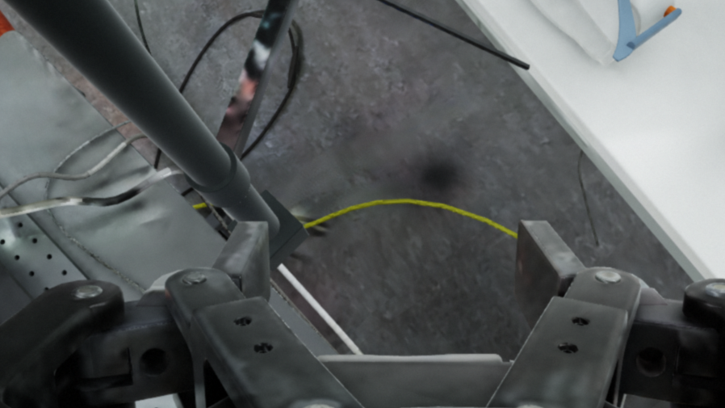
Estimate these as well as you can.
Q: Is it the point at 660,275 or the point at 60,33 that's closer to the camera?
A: the point at 60,33
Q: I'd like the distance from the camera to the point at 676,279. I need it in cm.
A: approx. 142.9 cm
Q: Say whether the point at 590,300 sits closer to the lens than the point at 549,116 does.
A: yep
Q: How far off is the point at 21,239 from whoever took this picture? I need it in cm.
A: approx. 73.3 cm
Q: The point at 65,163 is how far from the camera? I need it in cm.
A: approx. 76.5 cm
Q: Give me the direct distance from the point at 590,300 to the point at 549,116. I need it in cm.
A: approx. 148.4 cm
